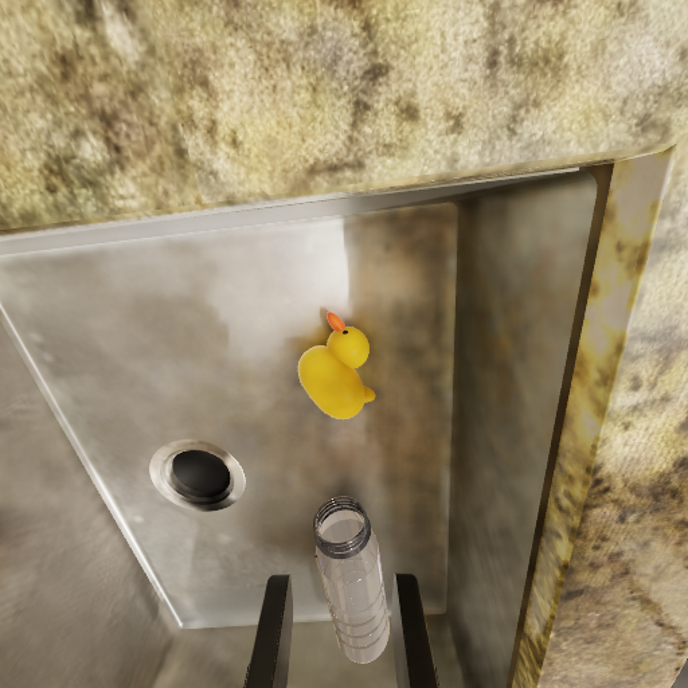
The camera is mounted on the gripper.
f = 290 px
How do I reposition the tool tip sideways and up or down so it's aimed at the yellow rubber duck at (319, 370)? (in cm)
1.9 cm to the left / 1.6 cm up.
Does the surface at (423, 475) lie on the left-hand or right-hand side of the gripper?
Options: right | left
right
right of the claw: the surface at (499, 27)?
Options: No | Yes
Yes
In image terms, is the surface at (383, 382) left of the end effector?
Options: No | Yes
No
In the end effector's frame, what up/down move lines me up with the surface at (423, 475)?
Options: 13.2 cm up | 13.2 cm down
13.2 cm down
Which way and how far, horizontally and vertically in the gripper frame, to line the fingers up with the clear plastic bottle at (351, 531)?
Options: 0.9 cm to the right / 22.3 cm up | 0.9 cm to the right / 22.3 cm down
0.9 cm to the right / 22.3 cm down
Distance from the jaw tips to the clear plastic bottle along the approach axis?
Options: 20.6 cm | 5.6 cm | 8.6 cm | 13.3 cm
20.6 cm
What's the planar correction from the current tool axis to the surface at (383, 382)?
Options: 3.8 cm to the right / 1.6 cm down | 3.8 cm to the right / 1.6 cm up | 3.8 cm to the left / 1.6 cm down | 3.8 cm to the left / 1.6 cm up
3.8 cm to the right / 1.6 cm down
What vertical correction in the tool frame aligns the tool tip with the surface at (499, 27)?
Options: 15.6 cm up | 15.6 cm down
15.6 cm up
